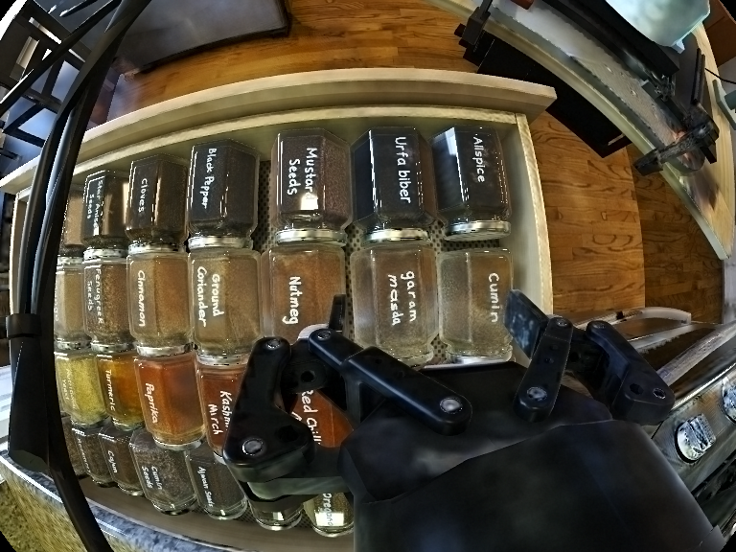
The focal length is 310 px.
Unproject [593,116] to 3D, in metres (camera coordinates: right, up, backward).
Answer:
(0.607, 0.429, -0.595)

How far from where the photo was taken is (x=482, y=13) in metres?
0.21

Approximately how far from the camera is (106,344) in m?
0.24

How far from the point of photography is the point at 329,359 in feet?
0.33

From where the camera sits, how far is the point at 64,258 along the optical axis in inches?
9.35

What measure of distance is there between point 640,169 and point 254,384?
0.43 m

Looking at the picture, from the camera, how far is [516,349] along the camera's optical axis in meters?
0.28

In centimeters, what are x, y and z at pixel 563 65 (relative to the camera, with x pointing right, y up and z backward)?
(21.1, 22.7, -23.1)

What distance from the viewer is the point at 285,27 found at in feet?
3.41

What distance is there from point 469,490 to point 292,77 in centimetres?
26.0

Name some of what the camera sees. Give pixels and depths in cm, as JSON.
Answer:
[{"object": "stove knob", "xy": [681, 429], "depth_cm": 16.7}, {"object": "dark spice jar", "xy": [383, 172], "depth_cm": 23.9}]

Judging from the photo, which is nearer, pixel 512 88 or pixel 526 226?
pixel 512 88

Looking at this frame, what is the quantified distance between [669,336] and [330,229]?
74.2 cm

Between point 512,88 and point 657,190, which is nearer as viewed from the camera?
point 512,88

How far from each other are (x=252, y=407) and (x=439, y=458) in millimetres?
51

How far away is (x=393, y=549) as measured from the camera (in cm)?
3.4

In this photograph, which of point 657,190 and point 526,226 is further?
point 657,190

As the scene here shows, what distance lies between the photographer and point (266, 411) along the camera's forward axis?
75 mm
